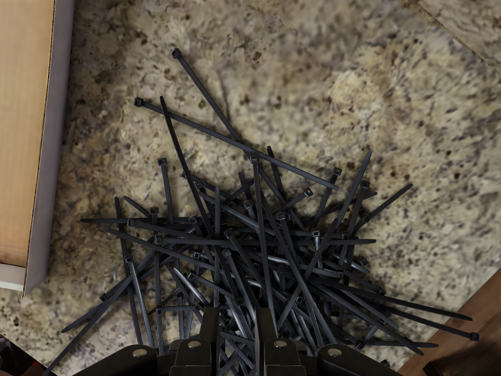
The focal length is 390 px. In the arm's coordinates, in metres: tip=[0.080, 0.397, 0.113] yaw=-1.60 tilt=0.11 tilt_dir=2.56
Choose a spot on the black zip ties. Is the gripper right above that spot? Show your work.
Black zip ties: at (228, 281)
Spot straight below the gripper: (246, 233)
Error right in the picture ≈ -0.016 m
Error up in the picture ≈ -0.035 m
Picture right, in the arm's axes = (cos(yaw), sin(yaw)) = (cos(-1.60), sin(-1.60)) = (-0.029, -1.000)
Picture up, in the arm's axes = (-sin(yaw), cos(yaw)) = (1.000, -0.029)
Move = error right × picture right + error up × picture up = -0.016 × (-0.029, -1.000) + (-0.035) × (1.000, -0.029) = (-0.035, 0.017) m
Goal = tip + move = (0.080, 0.397) + (-0.035, 0.017) = (0.045, 0.414) m
Length of the move = √((-0.035)² + 0.017²) = 0.039 m
Lined up (within 0.02 m)? 0.039 ≥ 0.02, so no
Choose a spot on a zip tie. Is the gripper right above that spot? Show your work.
Zip tie: at (267, 280)
Spot straight below the gripper: (246, 233)
Error right in the picture ≈ 0.018 m
Error up in the picture ≈ -0.033 m
Picture right, in the arm's axes = (cos(yaw), sin(yaw)) = (cos(-1.60), sin(-1.60)) = (-0.029, -1.000)
Picture up, in the arm's axes = (-sin(yaw), cos(yaw)) = (1.000, -0.029)
Move = error right × picture right + error up × picture up = 0.018 × (-0.029, -1.000) + (-0.033) × (1.000, -0.029) = (-0.034, -0.017) m
Goal = tip + move = (0.080, 0.397) + (-0.034, -0.017) = (0.046, 0.380) m
Length of the move = √((-0.034)² + (-0.017)²) = 0.038 m
Lined up (within 0.02 m)? 0.038 ≥ 0.02, so no
